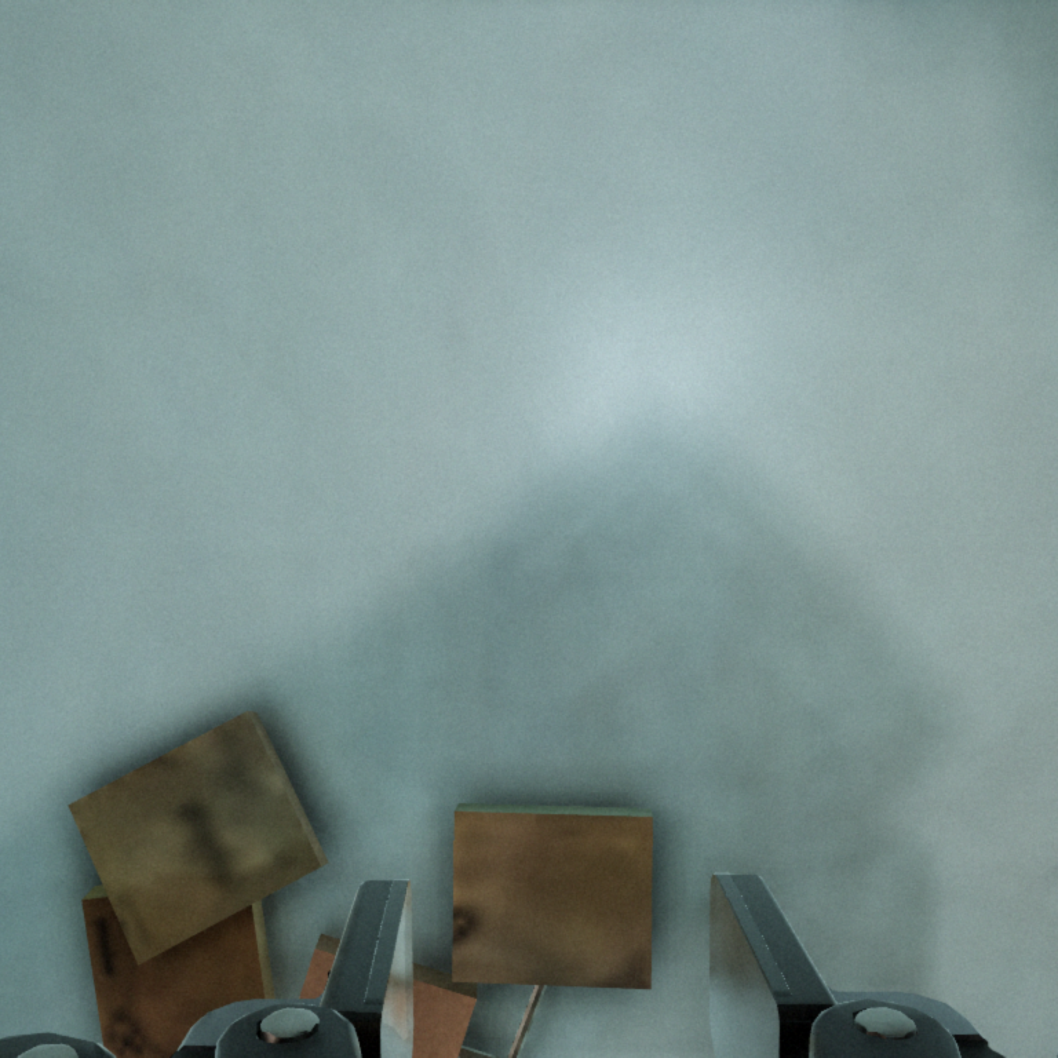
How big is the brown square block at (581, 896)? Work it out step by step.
Real size ≈ 2.8 cm
Endpoints: (453, 893), (651, 898)
Apparent size = √((651 − 453)² + (898 − 893)²) = 198 px
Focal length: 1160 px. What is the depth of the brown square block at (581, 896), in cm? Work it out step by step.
Depth = focal length × real size / apparent size = 1160 × 2.8 / 198 = 16.4 cm
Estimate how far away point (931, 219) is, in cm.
16.5
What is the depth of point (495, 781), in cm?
17.0
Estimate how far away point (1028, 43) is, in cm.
16.3
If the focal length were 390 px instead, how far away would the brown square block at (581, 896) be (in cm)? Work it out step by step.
Depth = focal length × real size / apparent size = 390 × 2.8 / 198 = 5.5 cm
